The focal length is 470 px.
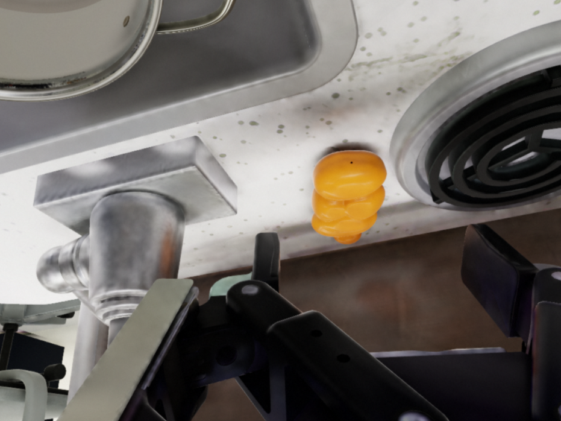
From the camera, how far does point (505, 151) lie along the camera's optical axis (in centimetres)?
23.7

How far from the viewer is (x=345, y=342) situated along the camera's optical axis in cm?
8.9

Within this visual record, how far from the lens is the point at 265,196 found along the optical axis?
278 millimetres

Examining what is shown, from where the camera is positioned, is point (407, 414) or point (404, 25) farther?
point (404, 25)

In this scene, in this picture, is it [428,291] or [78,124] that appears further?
[428,291]

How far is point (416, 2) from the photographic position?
16.7 cm

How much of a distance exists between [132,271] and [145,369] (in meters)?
0.133

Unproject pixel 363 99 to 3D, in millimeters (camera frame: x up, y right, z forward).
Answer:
(49, 37, 210)

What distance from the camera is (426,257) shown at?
326 millimetres

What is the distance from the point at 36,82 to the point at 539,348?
208mm

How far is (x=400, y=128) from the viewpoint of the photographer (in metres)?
0.224

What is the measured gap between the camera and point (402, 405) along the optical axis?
7.4 centimetres

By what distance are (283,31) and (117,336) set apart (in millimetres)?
148

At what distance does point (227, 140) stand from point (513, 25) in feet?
0.429

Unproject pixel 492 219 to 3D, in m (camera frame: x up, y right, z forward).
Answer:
(-0.006, 0.146, 0.322)

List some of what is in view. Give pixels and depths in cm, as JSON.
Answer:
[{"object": "orange lumpy toy", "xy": [346, 218], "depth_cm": 25.8}, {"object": "faucet", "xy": [176, 180], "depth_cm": 22.6}]

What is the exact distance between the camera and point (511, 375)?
0.290 feet

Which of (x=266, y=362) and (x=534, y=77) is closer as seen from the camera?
(x=266, y=362)
